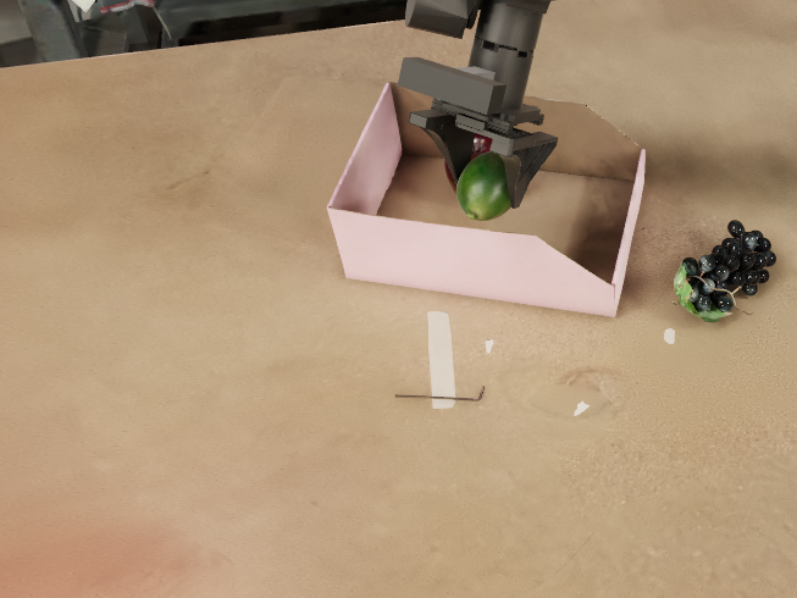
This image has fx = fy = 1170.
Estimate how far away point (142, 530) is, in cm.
110.3
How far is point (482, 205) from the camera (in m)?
1.10
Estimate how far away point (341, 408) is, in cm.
118.4
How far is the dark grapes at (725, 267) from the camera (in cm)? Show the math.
Physical size ≈ 10.6 cm
Opposite edges: (701, 319), (744, 230)
Apparent size = √((744 − 701)² + (319 − 230)²) = 99 px
Distance = focal length × physical size ÷ apparent size = 1170 × 10.6 ÷ 99 = 125.3 cm
